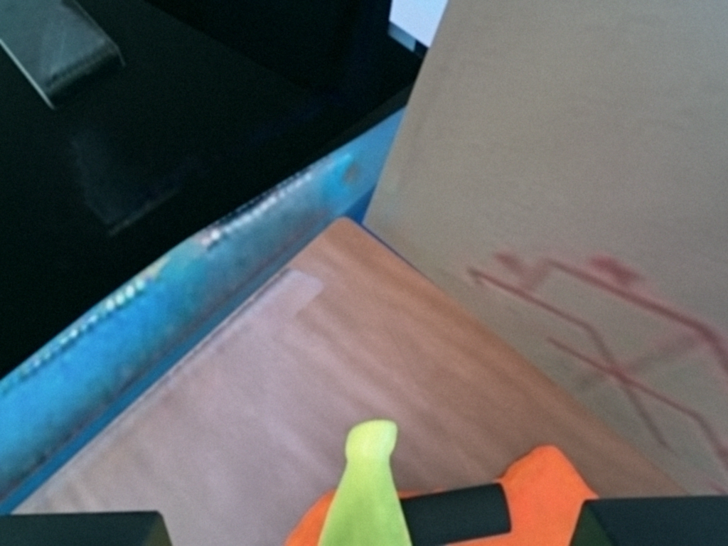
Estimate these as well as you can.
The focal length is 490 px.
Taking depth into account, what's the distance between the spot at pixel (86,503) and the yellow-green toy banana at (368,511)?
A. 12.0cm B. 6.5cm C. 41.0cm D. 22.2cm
A. 12.0cm
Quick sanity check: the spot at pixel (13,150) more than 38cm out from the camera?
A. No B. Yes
A. No
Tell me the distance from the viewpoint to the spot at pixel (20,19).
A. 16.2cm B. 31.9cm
B. 31.9cm
